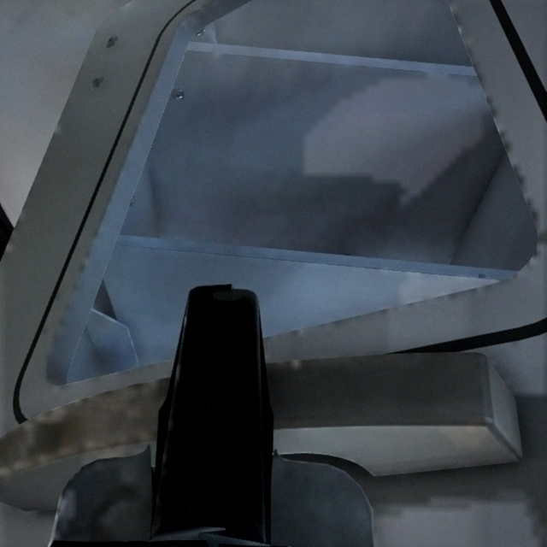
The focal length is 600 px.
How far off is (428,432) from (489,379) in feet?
0.040

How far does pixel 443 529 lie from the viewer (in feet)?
0.325

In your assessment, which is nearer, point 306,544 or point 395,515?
point 306,544

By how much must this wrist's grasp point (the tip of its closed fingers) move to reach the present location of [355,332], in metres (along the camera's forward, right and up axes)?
(0.034, 0.024, -0.005)

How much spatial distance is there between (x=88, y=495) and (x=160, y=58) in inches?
9.19

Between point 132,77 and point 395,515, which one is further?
point 132,77

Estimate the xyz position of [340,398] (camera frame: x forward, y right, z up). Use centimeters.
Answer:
(9.5, 1.1, -2.0)

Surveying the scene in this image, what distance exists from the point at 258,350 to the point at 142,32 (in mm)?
258

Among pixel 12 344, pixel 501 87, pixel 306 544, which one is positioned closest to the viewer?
pixel 306 544

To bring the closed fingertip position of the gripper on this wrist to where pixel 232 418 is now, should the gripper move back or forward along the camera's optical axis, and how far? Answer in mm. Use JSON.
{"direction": "back", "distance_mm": 24}

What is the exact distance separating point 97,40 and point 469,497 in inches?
12.05

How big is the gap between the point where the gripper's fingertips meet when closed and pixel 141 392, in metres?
0.029

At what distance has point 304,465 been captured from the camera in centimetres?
7.0

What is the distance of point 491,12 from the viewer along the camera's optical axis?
162mm

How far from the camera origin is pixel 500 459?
9.7 cm

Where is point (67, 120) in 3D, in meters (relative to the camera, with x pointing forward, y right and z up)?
(0.286, -0.099, 0.073)

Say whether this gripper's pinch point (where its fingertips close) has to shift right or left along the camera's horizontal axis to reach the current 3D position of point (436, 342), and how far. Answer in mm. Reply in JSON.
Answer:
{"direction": "right", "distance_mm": 39}

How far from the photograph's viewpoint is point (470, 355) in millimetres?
94

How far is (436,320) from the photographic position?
4.75 inches

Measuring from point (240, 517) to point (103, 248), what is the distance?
0.542ft

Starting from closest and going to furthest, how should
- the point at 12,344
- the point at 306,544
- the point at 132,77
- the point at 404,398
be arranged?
the point at 306,544
the point at 404,398
the point at 12,344
the point at 132,77

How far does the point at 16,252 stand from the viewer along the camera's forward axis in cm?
24.0

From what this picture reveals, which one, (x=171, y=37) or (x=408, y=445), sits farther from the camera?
(x=171, y=37)

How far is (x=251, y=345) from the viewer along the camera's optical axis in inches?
3.14

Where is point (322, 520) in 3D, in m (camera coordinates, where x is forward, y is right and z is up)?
(0.066, 0.005, -0.027)

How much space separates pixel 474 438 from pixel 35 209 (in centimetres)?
21.3

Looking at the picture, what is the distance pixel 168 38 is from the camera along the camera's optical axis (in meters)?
0.272
